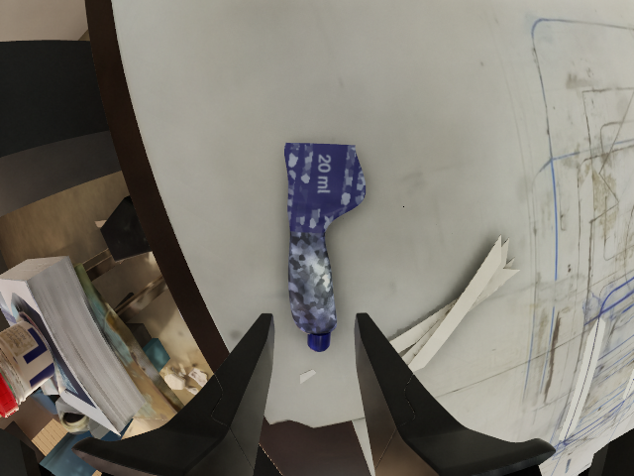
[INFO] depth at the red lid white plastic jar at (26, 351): 305 millimeters
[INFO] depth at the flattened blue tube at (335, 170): 124 millimeters
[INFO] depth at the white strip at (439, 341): 145 millimeters
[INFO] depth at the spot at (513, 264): 140 millimeters
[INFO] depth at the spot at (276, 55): 113 millimeters
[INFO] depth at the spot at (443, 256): 138 millimeters
